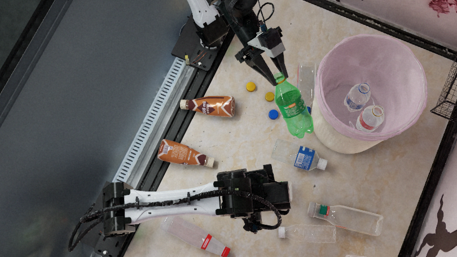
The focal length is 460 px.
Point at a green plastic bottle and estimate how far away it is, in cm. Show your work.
Pixel: (287, 91)
Endpoints: (276, 73), (304, 132)
Apparent span = sqrt((304 - 276)^2 + (132 - 73)^2) = 65 px
Physical span ≈ 14.8 cm
Depth = focal length * physical span / apparent span = 460 * 14.8 / 65 = 104.7 cm
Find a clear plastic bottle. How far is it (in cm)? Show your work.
Pixel: (307, 161)
Endpoints: (273, 147), (321, 163)
Apparent span = sqrt((321 - 273)^2 + (163 - 147)^2) = 51 px
Physical span ≈ 14.4 cm
Depth = focal length * physical span / apparent span = 460 * 14.4 / 51 = 129.9 cm
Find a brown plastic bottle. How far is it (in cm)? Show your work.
Pixel: (182, 155)
Endpoints: (159, 148), (209, 161)
Apparent span = sqrt((209 - 159)^2 + (161 - 148)^2) = 52 px
Physical span ≈ 14.7 cm
Depth = focal length * physical span / apparent span = 460 * 14.7 / 52 = 130.0 cm
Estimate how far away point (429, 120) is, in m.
1.378
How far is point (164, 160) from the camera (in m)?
1.317
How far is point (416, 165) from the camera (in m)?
1.348
